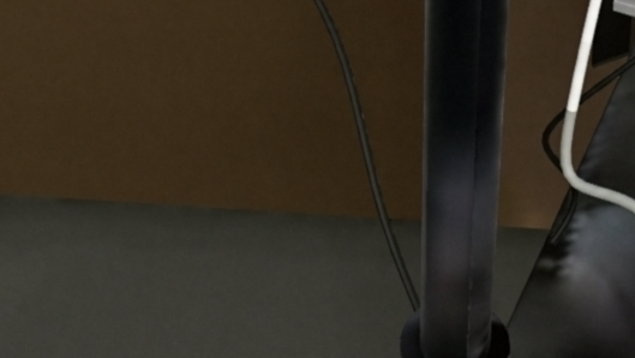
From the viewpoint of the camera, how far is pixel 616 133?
111.3 centimetres

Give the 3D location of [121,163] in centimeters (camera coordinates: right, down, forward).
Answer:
(-16.0, -1.2, 199.8)

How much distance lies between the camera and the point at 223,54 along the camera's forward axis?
1.856m

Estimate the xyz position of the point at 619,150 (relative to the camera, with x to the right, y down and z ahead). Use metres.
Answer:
(0.136, -0.013, 1.108)

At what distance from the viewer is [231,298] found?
209.7 centimetres

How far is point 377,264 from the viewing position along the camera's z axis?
2109 millimetres

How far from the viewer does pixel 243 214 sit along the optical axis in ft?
7.033

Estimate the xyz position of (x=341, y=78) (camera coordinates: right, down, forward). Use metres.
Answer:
(0.018, -0.076, 1.867)

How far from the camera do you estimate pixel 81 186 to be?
2.033 metres

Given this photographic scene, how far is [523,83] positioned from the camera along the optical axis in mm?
1848

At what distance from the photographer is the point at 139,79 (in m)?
1.895

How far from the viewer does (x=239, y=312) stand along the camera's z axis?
2089 mm
